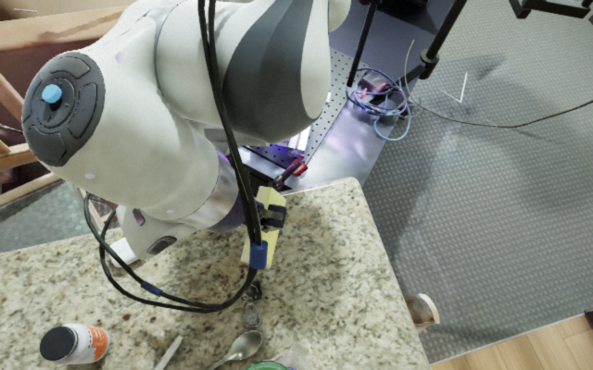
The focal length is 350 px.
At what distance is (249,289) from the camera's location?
0.591 metres

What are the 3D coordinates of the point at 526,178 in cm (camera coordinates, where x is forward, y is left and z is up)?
(187.0, -121.5, 3.7)

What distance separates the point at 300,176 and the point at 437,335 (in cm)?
104.3

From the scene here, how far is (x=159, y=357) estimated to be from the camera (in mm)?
539

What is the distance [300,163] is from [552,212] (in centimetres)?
156.2

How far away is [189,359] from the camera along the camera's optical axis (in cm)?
54.1

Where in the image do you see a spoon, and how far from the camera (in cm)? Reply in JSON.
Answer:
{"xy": [248, 345], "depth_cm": 55.1}

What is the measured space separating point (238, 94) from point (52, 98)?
110mm

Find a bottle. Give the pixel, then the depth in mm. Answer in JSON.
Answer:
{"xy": [87, 343], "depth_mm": 473}

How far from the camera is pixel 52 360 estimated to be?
437mm

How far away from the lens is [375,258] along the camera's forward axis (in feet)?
2.067

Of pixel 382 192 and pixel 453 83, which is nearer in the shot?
pixel 382 192

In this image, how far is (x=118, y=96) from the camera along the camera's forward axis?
0.701ft

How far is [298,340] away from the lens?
1.848 feet

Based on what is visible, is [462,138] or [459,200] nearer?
[459,200]

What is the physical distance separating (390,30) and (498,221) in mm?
1116

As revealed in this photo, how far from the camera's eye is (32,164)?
1701 millimetres

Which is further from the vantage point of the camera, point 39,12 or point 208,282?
point 39,12

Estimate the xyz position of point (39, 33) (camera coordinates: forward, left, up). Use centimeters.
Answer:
(115.7, 84.0, 49.5)
